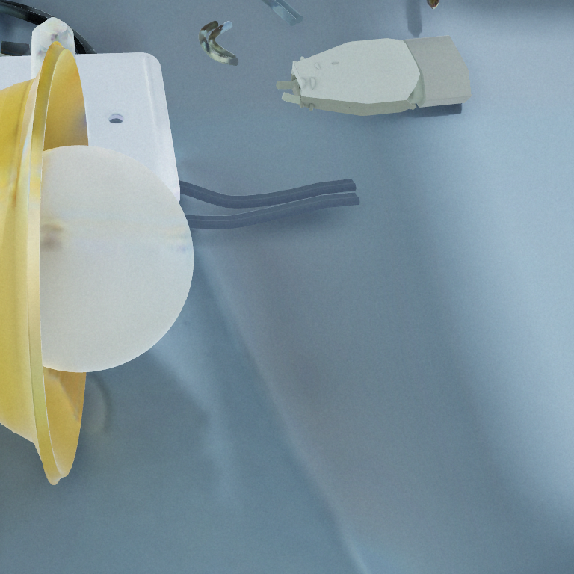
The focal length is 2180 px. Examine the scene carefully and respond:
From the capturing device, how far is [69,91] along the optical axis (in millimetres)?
608

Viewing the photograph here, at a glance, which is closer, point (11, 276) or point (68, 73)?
point (11, 276)

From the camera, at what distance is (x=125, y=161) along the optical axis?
1.877ft

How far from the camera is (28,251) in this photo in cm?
52.8

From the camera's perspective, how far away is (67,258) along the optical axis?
55.2cm

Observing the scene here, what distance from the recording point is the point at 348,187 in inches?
27.84

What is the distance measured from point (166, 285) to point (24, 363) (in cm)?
4.6

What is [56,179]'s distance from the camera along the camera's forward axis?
560mm

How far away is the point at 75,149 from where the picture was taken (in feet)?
1.878

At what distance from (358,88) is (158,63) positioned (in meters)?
0.075

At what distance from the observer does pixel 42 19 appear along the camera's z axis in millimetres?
771

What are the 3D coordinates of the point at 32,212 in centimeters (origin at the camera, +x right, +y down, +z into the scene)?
(-6.2, -1.8, 52.9)

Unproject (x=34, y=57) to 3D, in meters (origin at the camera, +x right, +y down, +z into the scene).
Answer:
(-0.075, -0.068, 0.648)

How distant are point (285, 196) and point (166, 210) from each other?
13.8 cm

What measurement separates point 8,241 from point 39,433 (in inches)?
1.95

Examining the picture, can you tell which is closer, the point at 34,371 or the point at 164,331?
the point at 34,371

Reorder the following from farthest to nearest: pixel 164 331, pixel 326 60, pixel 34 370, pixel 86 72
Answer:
1. pixel 326 60
2. pixel 86 72
3. pixel 164 331
4. pixel 34 370
